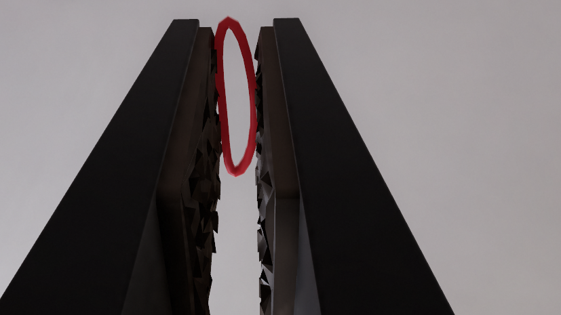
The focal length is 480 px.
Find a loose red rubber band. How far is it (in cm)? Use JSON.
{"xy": [222, 114], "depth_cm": 7.9}
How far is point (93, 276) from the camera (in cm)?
3.0
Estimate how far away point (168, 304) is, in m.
0.044
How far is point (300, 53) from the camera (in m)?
0.062
